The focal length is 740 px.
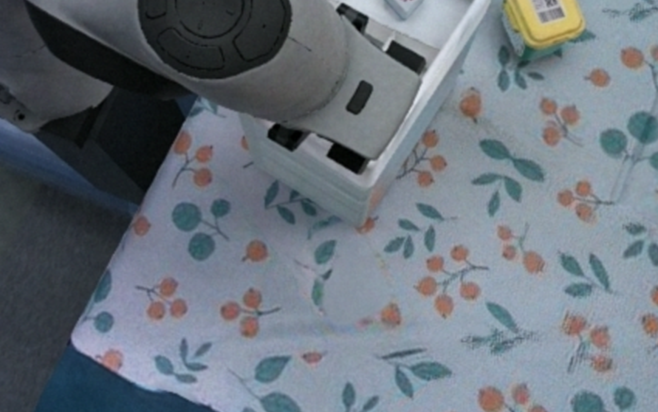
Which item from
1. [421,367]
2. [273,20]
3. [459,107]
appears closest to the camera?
[273,20]

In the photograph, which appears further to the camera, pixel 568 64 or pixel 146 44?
pixel 568 64

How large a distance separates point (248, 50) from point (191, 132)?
555mm

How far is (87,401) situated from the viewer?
81.3 centimetres

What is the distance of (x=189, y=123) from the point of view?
2.902 feet

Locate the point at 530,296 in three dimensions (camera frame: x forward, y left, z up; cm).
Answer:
(84.1, -22.4, -10.1)

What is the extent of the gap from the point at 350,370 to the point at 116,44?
53.0 centimetres

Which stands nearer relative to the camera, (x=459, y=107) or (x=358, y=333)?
(x=358, y=333)

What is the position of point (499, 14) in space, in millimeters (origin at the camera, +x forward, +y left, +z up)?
(918, -209, 235)

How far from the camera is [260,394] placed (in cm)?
81.5

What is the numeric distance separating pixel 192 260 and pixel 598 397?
468 mm

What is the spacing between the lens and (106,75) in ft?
1.320

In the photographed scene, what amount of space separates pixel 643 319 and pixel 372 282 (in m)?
0.300

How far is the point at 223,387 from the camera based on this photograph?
81.6cm

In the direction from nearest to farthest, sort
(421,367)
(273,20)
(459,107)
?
(273,20) → (421,367) → (459,107)

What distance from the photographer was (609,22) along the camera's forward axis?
916mm

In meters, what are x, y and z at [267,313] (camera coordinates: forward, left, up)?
(0.835, 0.070, -0.120)

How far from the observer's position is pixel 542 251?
85.2 centimetres

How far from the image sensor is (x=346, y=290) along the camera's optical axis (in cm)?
84.1

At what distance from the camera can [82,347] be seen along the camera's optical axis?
0.825m

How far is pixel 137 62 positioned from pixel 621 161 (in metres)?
0.657

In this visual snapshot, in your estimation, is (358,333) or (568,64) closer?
(358,333)

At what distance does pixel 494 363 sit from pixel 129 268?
42.1 centimetres
